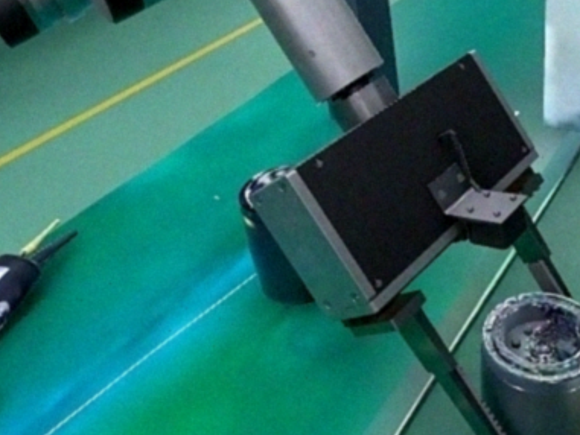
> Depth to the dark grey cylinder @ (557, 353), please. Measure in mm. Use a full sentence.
The estimated depth of the dark grey cylinder @ (557, 353) from the camera is 352 millimeters.
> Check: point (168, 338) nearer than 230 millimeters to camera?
No
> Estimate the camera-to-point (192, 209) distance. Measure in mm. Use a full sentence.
The depth of point (192, 209) is 691 millimeters.
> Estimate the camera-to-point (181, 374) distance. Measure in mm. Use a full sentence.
Point (181, 374) appears at a camera distance of 511 millimeters.
